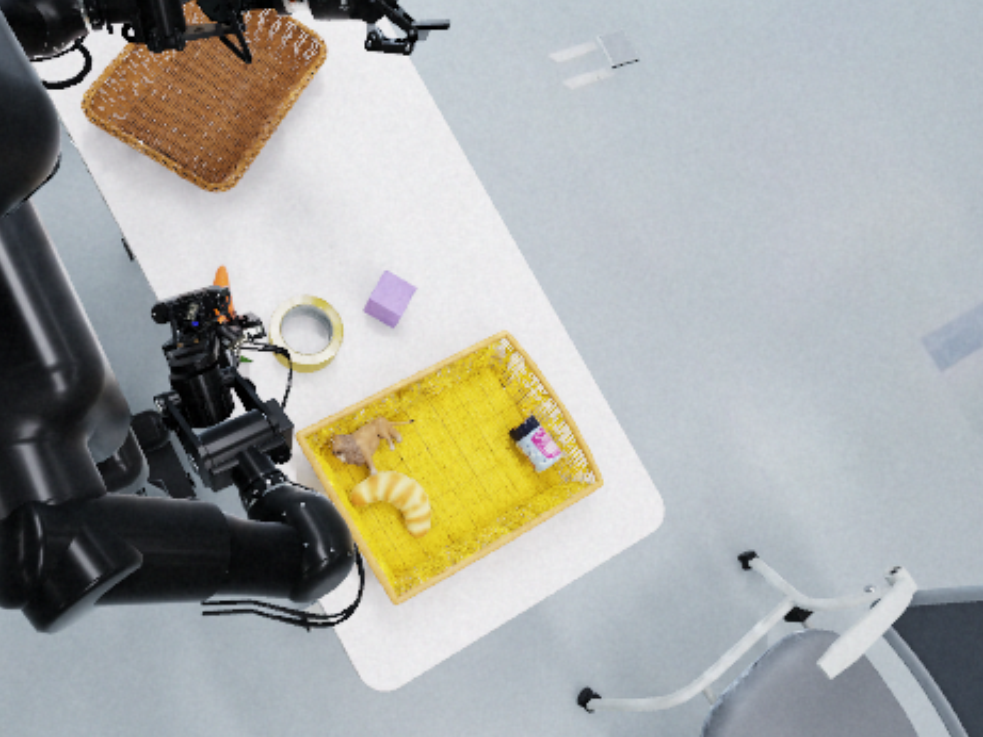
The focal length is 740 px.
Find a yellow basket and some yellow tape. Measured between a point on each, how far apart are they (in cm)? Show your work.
Yellow basket: at (468, 465), depth ≈ 118.5 cm
Yellow tape: at (284, 312), depth ≈ 112.2 cm
Gap across the image ≈ 36.6 cm
Depth gap = 118.5 - 112.2 = 6.3 cm
Straight-line distance = √(gap across the image² + depth gap²) = √(36.6² + 6.3²) = 37.1 cm
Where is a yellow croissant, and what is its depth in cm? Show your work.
Pixel: (376, 490)
Opposite edges: (364, 481), (430, 516)
Size in pixels = √((430 - 364)² + (516 - 481)²) = 75 px
Actual size ≈ 11.2 cm
Depth = focal length × actual size / size in pixels = 740 × 11.2 / 75 = 110.5 cm
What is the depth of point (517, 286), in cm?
128.8
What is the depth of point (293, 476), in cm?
111.5
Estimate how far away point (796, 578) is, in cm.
216.6
